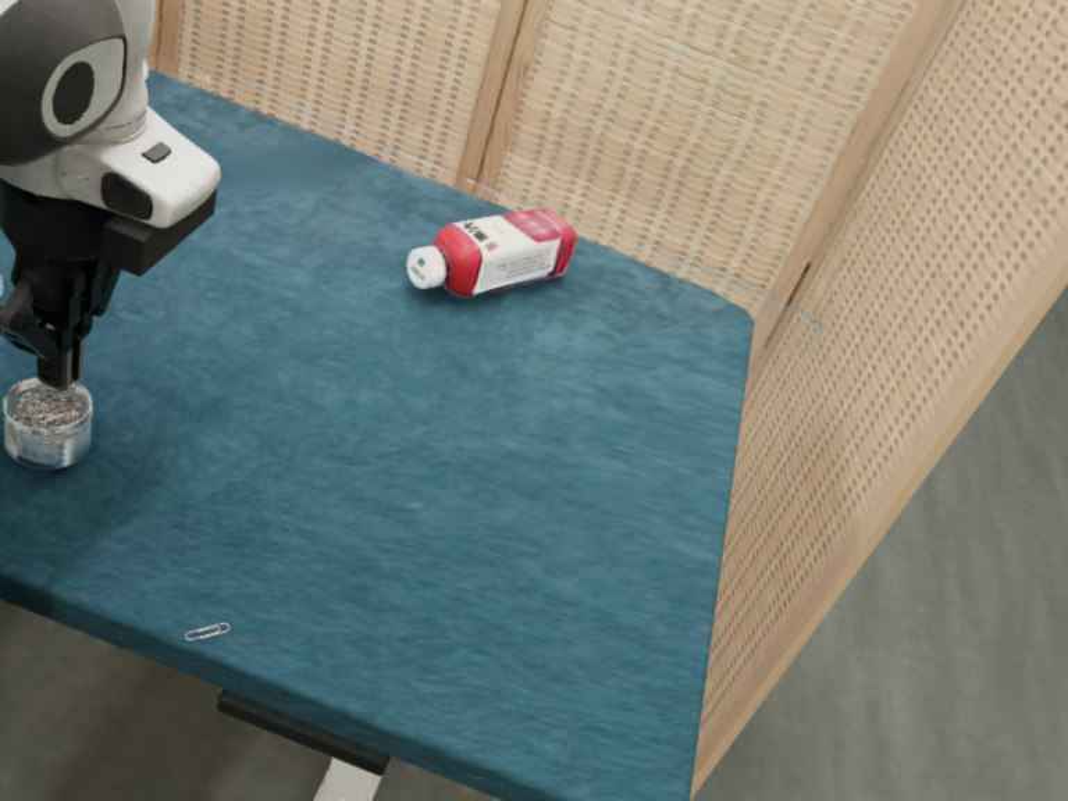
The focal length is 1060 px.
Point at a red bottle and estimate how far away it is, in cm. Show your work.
Pixel: (536, 237)
Endpoints: (499, 215), (514, 286)
Apparent span = sqrt((514 - 499)^2 + (286 - 215)^2) = 73 px
True span ≈ 7.4 cm
Distance from the camera = focal length * true span / apparent span = 1060 * 7.4 / 73 = 107.5 cm
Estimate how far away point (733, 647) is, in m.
1.422
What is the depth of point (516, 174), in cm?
158.1
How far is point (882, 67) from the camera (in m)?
1.331
